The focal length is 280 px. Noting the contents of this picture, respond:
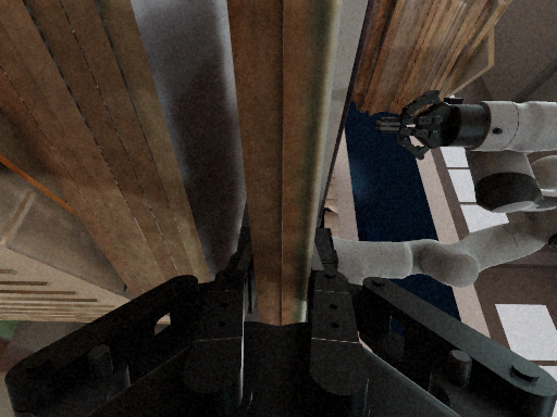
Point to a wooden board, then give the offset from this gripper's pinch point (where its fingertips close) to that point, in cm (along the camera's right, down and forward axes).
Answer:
(25, 164), offset (-12.9, -5.3, -1.5)

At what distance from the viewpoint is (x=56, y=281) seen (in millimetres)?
197

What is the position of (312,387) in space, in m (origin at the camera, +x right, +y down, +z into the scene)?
(0.007, 0.036, 0.056)

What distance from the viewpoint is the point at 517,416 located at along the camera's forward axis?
64 millimetres

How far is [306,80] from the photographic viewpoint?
0.226 ft

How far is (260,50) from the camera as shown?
0.066m

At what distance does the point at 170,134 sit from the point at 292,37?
0.093 metres

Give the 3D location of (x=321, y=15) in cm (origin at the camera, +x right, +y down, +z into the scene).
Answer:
(0.9, -4.2, 6.0)

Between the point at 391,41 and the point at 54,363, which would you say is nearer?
the point at 54,363

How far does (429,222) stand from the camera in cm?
141.8

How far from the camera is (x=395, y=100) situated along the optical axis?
0.701 metres

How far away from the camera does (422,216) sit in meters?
1.435

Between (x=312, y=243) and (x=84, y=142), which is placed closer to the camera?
(x=312, y=243)

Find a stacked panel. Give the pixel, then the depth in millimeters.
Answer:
(44, 10), 102 millimeters

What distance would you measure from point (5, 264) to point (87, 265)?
4.2cm

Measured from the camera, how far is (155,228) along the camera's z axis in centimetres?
17.9

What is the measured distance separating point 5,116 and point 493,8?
0.754 metres
